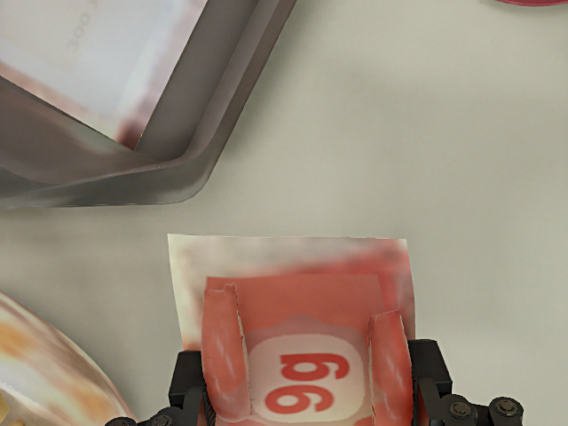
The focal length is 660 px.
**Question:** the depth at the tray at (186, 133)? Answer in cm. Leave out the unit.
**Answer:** 21.7

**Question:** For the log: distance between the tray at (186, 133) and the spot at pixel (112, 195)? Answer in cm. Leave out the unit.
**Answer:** 3.2

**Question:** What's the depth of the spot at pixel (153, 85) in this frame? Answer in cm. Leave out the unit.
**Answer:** 21.2

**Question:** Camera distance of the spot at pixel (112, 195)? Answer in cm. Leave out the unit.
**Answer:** 20.5

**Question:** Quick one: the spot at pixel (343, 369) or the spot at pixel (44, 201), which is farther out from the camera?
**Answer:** spot at pixel (44, 201)

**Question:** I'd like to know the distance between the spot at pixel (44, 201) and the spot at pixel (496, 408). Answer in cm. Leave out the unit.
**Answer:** 14.3

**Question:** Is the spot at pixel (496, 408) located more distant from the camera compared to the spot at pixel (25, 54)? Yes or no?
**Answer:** No.

